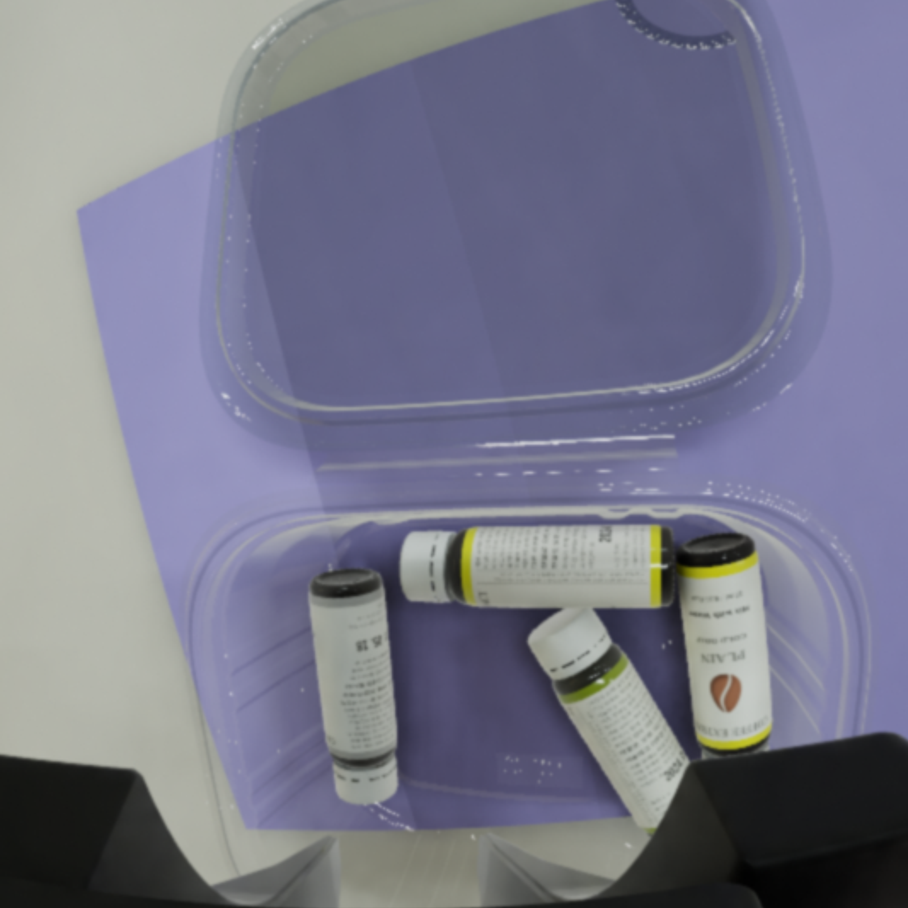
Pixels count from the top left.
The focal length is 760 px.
the white vial located at column 348, row 712 approach-axis distance ahead of gripper:
0.080 metres
the point at column 610, row 711 approach-axis distance ahead of gripper:
0.057 metres
the point at column 60, row 295 approach-axis distance ahead of gripper:
0.183 metres
